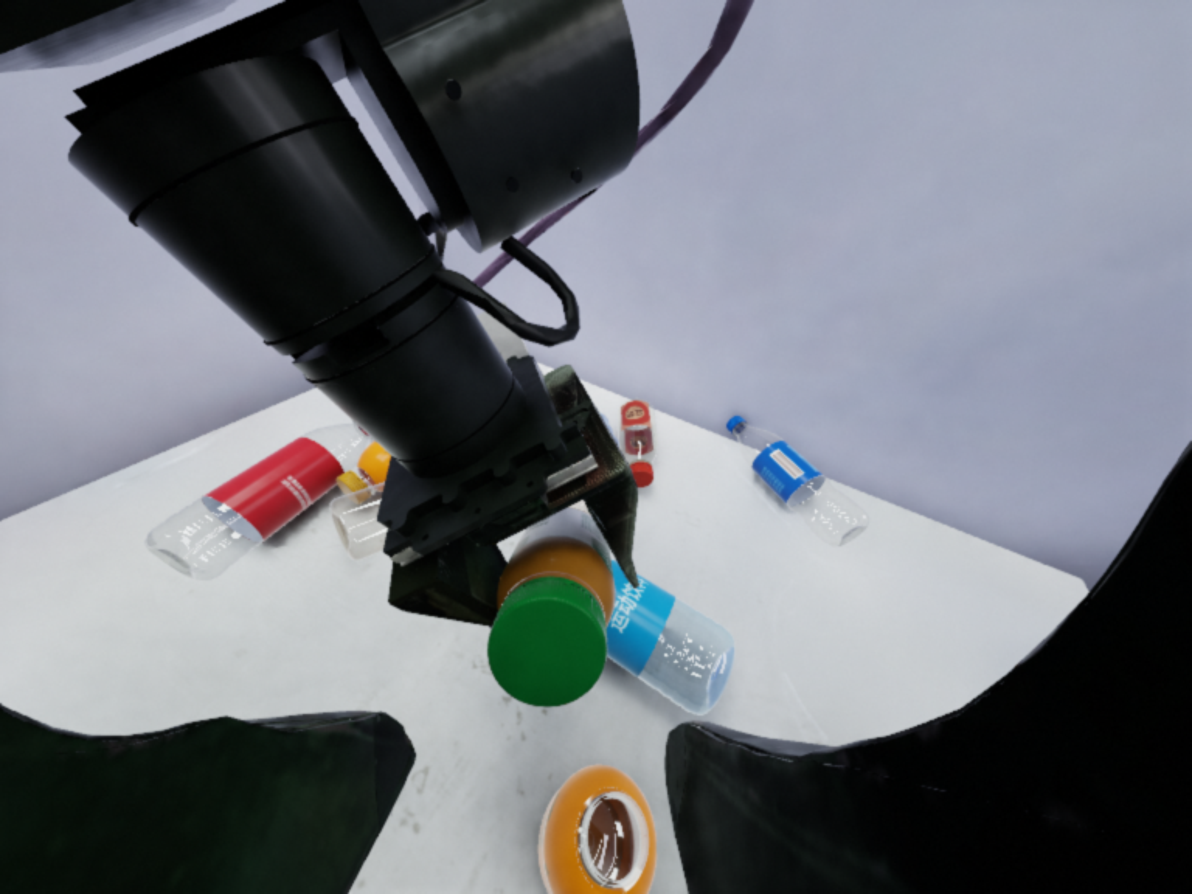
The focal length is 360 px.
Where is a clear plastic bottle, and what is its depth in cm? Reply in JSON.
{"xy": [208, 523], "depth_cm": 31.7}
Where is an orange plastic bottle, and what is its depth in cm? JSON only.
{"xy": [609, 854], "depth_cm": 24.6}
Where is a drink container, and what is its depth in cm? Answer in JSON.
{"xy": [632, 410], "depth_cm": 54.3}
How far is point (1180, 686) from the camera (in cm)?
1.3
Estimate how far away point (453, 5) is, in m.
0.080
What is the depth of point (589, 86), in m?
0.094
